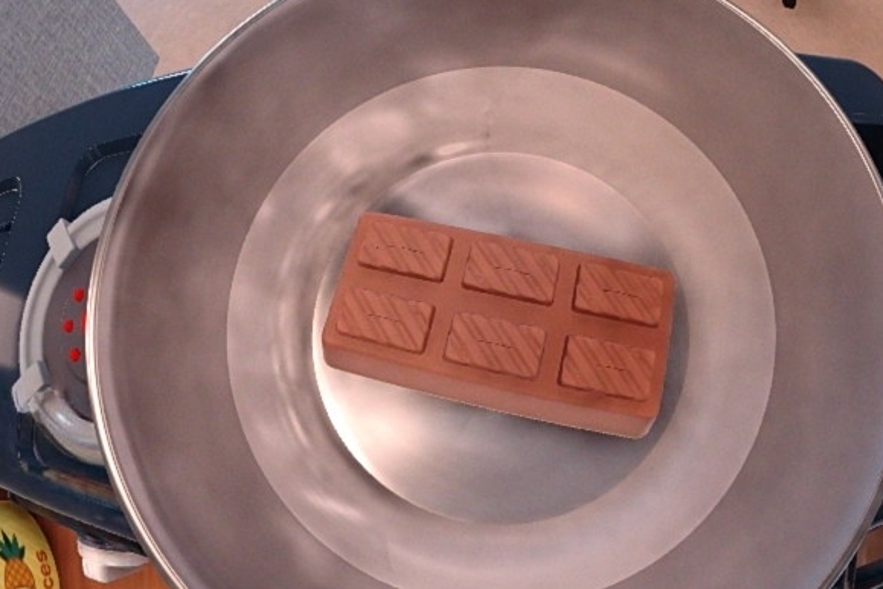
1. Before I pick it up, is the brown chocolate bar seen at (574,360) wider than 5.5 cm?
Nope.
2. In this picture, how far from the camera is the brown chocolate bar seen at (574,360) (cm)? Leave out the unit.
7.6
